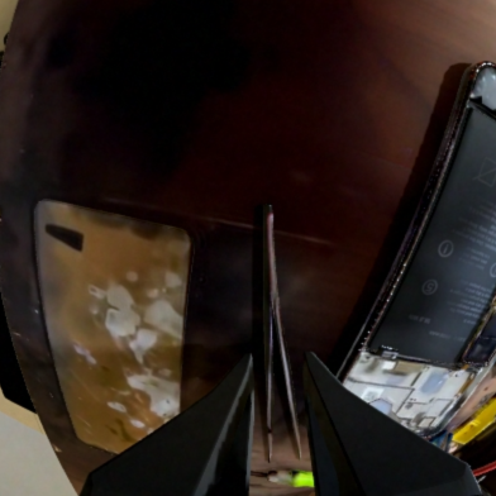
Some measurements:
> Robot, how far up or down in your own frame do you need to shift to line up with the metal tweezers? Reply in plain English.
A correction of 2.4 cm up.
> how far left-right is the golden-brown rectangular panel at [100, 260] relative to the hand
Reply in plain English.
Maybe 6.9 cm left.
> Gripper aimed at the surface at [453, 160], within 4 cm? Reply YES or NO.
NO
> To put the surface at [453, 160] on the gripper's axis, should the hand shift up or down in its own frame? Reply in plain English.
For pointing at the surface at [453, 160], the required vertical shift in the tool frame is up.
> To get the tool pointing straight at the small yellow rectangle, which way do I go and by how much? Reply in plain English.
Needs 12.7 cm right and 6.4 cm down to point at the small yellow rectangle.
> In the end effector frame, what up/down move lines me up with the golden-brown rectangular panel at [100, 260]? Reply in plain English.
I'd say 3.6 cm up.
